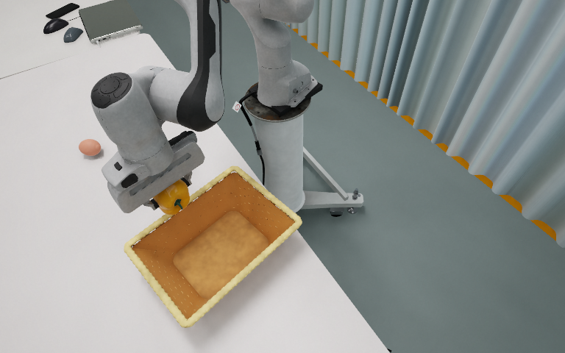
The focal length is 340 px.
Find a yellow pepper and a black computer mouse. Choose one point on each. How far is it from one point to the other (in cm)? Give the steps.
Yellow pepper: pixel (176, 201), depth ≈ 72.6 cm
Black computer mouse: pixel (60, 23), depth ≈ 155.3 cm
Difference in the image plane ≈ 109.6 cm
Depth difference = 155.3 - 72.6 = 82.7 cm
Straight-line distance = √(difference in the image plane² + depth difference²) = √(109.6² + 82.7²) = 137.3 cm
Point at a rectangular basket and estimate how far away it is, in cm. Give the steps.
Pixel: (196, 257)
Edges: (153, 290), (264, 187)
Size in the image = √((264 - 153)² + (290 - 187)²) = 151 px
Real size ≈ 33.1 cm
Distance = focal length · real size / size in the image = 340 · 33.1 / 151 = 74.5 cm
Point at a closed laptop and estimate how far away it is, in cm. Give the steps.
Pixel: (110, 23)
Edges: (84, 27), (133, 12)
Size in the image = √((133 - 84)² + (27 - 12)²) = 51 px
Real size ≈ 22.6 cm
Distance = focal length · real size / size in the image = 340 · 22.6 / 51 = 150.7 cm
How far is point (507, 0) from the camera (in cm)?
136.4
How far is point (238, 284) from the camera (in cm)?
78.2
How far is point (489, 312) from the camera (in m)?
1.427
